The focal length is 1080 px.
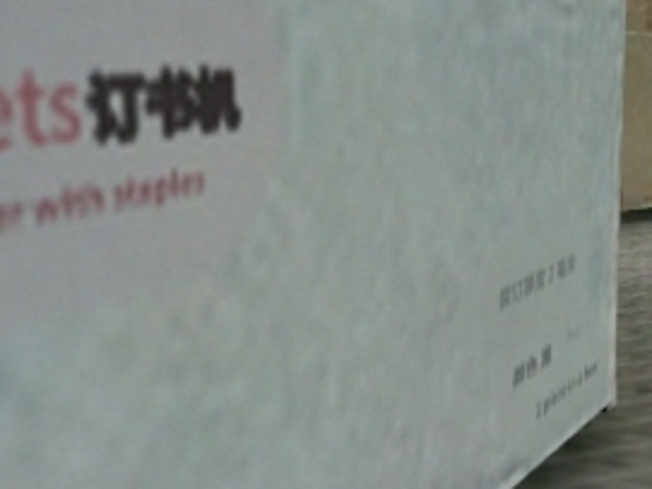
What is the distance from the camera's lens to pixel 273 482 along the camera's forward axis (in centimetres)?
7.6

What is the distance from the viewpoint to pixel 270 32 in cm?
7.0

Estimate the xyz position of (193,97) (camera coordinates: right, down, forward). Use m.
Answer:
(-0.007, -0.008, 0.065)

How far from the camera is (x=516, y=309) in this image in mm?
111

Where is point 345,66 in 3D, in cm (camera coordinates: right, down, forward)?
(0.2, -1.3, 7.8)

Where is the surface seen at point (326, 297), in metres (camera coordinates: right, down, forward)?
(0.000, 0.004, 0.079)

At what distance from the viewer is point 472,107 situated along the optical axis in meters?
0.097

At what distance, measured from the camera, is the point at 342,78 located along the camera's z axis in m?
0.078

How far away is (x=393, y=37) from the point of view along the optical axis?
84mm

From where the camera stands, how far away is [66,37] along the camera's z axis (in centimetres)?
5.6

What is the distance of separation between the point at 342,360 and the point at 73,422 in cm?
2.7

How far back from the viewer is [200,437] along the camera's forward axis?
6.8 centimetres

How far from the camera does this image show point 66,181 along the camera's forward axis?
5.7cm
